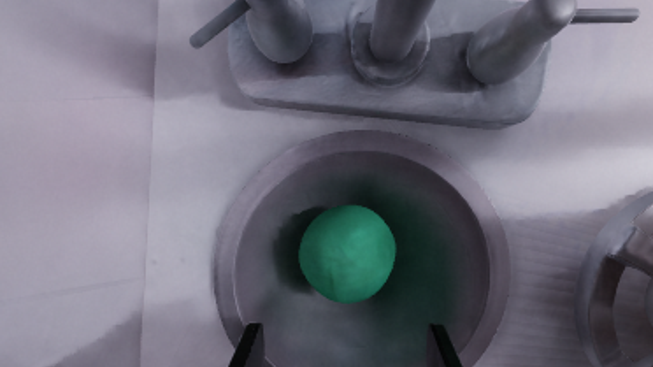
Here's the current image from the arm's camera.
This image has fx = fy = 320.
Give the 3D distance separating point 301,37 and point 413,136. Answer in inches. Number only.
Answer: 3.0
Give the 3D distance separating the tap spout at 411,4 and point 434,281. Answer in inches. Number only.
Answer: 6.9
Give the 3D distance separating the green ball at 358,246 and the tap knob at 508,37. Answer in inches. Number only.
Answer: 4.7
